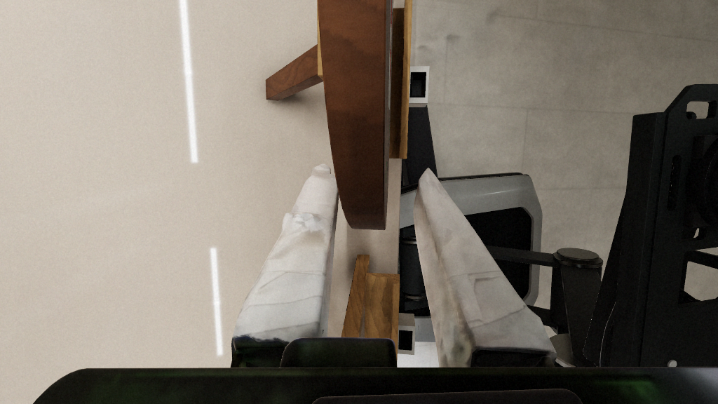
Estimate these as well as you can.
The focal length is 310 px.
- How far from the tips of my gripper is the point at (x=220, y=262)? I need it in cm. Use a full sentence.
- The straight-line distance between the gripper tips and the point at (x=220, y=262) is 13.3 centimetres.
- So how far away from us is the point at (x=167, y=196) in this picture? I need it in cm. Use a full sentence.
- From where the picture was taken, the point at (x=167, y=196) is about 19.3 centimetres away.
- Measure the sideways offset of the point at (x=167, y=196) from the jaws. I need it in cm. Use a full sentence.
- The left-right offset of the point at (x=167, y=196) with respect to the end effector is 12.5 centimetres left.
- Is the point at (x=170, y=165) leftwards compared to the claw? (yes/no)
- yes
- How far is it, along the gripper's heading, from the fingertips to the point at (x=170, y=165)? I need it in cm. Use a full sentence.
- The axial distance from the jaws to the point at (x=170, y=165) is 5.3 centimetres.
